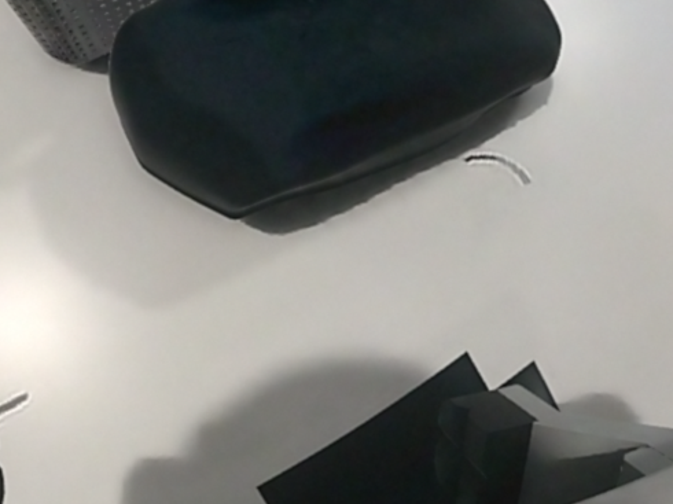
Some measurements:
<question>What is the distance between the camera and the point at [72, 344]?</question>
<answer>7.7 in or so.</answer>
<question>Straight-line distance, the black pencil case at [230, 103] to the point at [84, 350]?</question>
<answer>4.4 in or so.</answer>
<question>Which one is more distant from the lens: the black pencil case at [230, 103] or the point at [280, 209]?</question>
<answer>It would be the point at [280, 209].</answer>
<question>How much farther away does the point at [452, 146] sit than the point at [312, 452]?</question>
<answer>I'd say 1.6 in.</answer>
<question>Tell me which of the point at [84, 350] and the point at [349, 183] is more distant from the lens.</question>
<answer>I'd go with the point at [349, 183].</answer>
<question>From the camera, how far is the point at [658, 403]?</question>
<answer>The point at [658, 403] sits about 9.8 in away.</answer>
